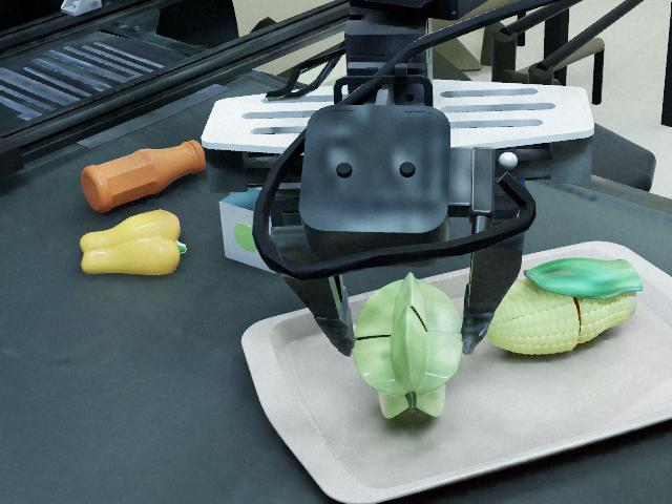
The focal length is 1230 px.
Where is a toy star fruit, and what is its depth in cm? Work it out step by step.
Location: (421, 379)
Edge pixels: (354, 345), (449, 380)
Size in pixels = √((449 − 354)² + (380 − 345)²) = 101 px
Actual size ≈ 4.6 cm
Distance from the camera = focal length × actual size ÷ size in pixels = 1230 × 4.6 ÷ 101 = 56.0 cm
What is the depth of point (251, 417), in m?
0.56
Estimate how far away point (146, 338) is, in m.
0.62
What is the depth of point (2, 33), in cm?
98.5
